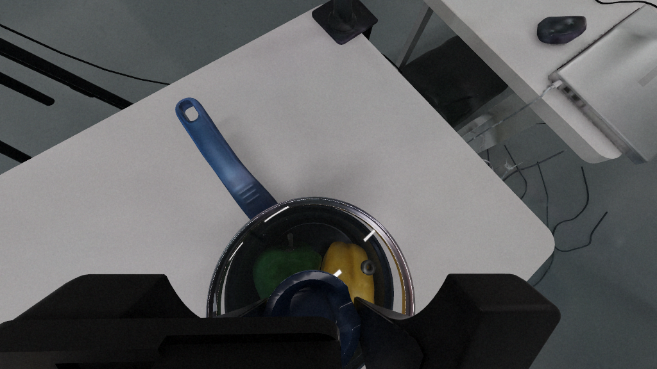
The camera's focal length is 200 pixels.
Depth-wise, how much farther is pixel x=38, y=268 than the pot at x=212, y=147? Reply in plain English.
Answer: The depth gap between the pot at x=212, y=147 and the farther pixel x=38, y=268 is 5.2 cm.
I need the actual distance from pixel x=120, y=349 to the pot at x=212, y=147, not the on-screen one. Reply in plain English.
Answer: Between pixel x=120, y=349 and the pot at x=212, y=147, the distance is 22.2 cm.
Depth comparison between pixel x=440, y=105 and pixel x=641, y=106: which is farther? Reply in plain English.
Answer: In terms of distance to the camera, between pixel x=440, y=105 and pixel x=641, y=106 the larger belongs to pixel x=440, y=105.
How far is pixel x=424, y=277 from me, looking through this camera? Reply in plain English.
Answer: The range from the camera to pixel x=424, y=277 is 29.7 cm.
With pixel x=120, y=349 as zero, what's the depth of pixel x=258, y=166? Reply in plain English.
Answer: Relative to pixel x=120, y=349, pixel x=258, y=166 is further back by 29.1 cm.
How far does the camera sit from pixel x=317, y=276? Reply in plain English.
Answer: Seen from the camera, pixel x=317, y=276 lies at a depth of 12.9 cm.
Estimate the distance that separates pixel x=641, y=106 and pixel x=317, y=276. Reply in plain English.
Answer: The distance from pixel x=641, y=106 to pixel x=317, y=276 is 65.5 cm.
